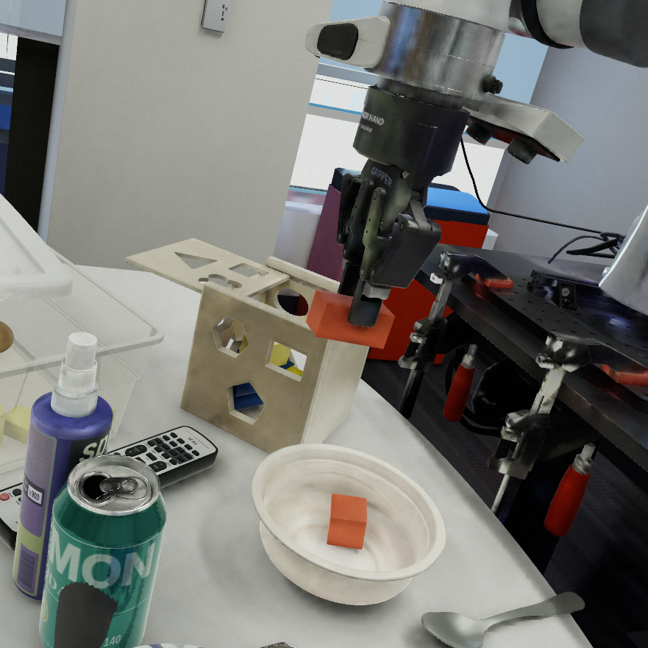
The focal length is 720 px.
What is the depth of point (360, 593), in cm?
50.9
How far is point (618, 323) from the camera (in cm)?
82.2
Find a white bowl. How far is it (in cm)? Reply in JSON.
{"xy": [296, 522], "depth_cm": 60.3}
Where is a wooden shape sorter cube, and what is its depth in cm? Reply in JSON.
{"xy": [275, 428], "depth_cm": 69.0}
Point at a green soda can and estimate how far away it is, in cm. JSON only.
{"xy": [108, 577], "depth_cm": 41.0}
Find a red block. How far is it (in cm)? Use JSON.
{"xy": [330, 315], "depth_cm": 55.0}
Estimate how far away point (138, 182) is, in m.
2.100
